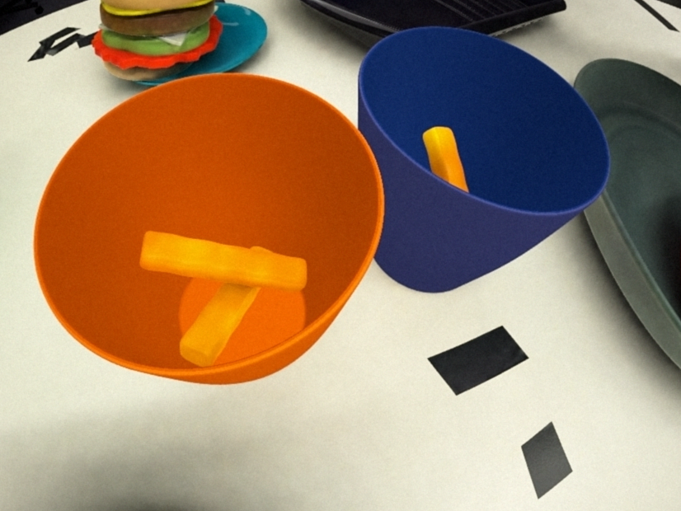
Of the yellow fry at [232, 265] and the spot at [88, 58], the camera is farther from the spot at [88, 58].
Straight-line distance, the spot at [331, 386] to the yellow fry at [232, 265]: 2.2in.
From where the picture was taken, the spot at [473, 25] is about 8.4in away.
In this image, the depth of the spot at [629, 455] is roughly 5.2in.
Along the camera's viewing axis, the spot at [65, 43] is 9.0in out.
The spot at [381, 476] lies at roughly 4.9in from the camera.
